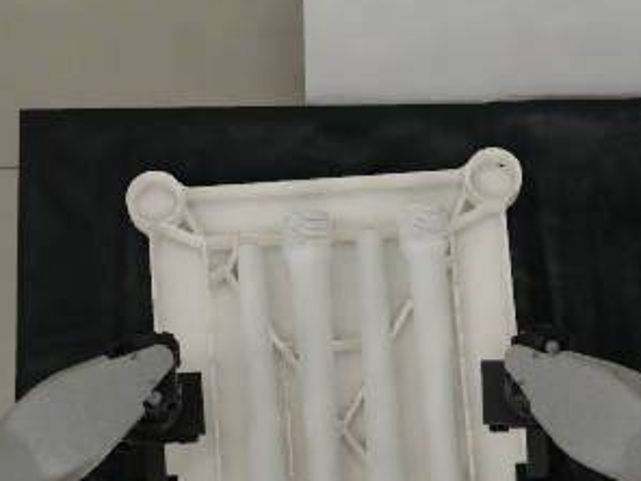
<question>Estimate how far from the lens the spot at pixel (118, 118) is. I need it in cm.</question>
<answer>363cm, roughly.</answer>
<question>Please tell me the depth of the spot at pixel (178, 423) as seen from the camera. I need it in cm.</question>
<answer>338cm, roughly.</answer>
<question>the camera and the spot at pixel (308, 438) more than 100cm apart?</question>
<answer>yes</answer>
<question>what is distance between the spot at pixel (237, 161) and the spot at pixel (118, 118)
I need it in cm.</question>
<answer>My estimate is 14cm.</answer>
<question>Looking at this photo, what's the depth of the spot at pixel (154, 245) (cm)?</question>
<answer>Its depth is about 358cm.</answer>
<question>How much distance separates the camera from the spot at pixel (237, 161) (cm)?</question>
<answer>361cm from the camera.</answer>
